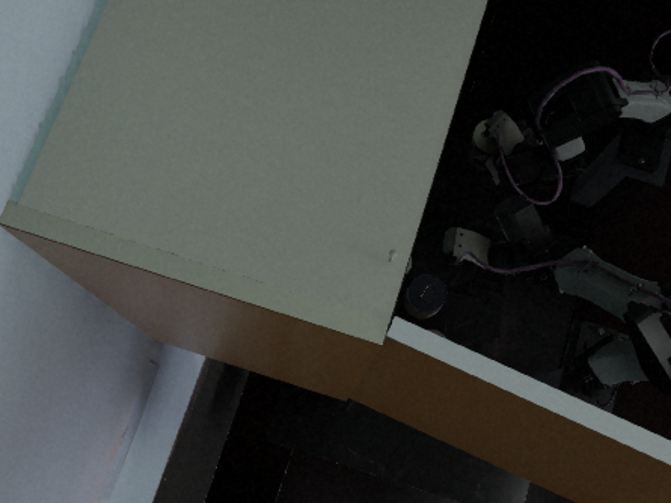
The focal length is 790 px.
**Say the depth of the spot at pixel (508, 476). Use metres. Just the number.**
1.8

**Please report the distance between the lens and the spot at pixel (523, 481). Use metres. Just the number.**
1.8

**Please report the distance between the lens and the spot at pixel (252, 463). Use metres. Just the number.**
2.5

